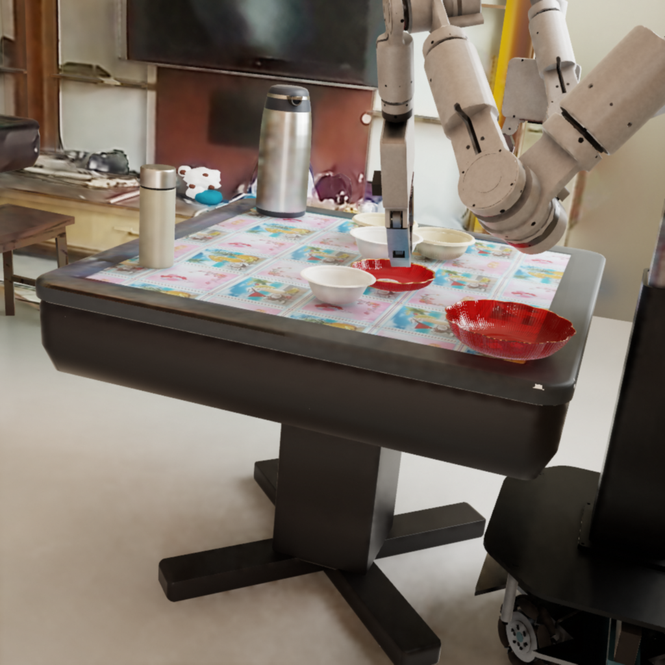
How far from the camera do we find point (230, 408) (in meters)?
1.50

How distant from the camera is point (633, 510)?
1.64 metres

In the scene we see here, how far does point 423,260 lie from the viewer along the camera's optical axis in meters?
1.89

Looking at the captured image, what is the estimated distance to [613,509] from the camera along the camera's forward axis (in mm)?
1655

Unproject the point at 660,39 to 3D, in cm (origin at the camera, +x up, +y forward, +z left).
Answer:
(34.0, 103.5, -38.1)

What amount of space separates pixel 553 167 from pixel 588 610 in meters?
0.81

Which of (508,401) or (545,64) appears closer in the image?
(508,401)

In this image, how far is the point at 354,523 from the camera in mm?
1879

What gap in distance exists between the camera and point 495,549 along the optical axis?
5.452 ft

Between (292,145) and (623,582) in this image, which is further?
(292,145)

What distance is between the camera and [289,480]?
190.2 centimetres

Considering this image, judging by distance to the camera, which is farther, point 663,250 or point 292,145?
point 292,145

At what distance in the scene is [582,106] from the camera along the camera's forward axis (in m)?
1.07

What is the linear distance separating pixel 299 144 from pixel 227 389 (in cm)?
83.3

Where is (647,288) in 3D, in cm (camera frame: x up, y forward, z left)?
(7.6, 151.8, -53.7)

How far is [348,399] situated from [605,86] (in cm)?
60.4

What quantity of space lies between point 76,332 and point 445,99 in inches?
30.23
